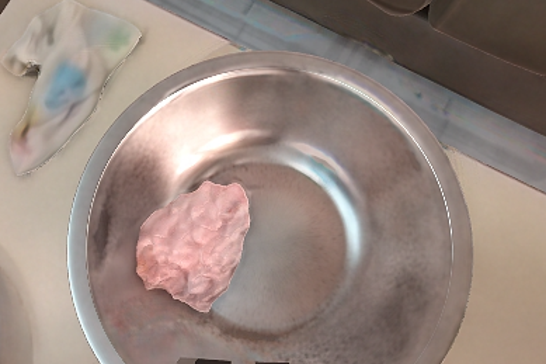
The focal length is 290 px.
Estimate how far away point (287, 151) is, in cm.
29.1
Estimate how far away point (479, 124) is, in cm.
76.9
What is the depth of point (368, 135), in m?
0.24
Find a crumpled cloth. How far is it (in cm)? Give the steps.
Pixel: (100, 41)
Endpoints: (8, 150), (94, 10)
Apparent size = √((94 - 8)² + (150 - 10)²) = 164 px
True size ≈ 17.5 cm
Distance = focal length × true size / apparent size = 290 × 17.5 / 164 = 30.9 cm
